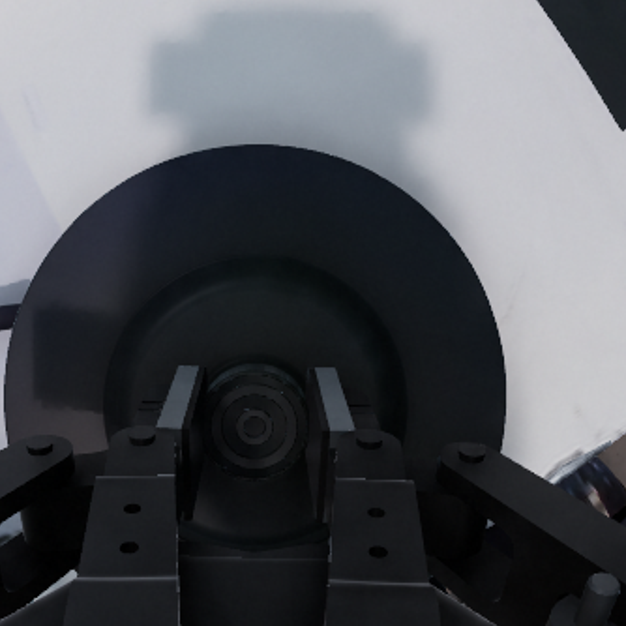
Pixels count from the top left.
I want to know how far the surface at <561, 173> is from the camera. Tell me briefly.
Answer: 21.3 cm from the camera.
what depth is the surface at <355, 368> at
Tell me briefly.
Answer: The camera is 16.4 cm from the surface at <355, 368>.
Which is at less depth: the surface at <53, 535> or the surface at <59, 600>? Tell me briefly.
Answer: Going with the surface at <59, 600>.
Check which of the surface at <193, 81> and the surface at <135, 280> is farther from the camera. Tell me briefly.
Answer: The surface at <193, 81> is farther.
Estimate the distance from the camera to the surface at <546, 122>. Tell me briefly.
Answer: 21.3 cm or so.
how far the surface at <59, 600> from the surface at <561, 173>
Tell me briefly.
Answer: Roughly 20.8 cm in a straight line.
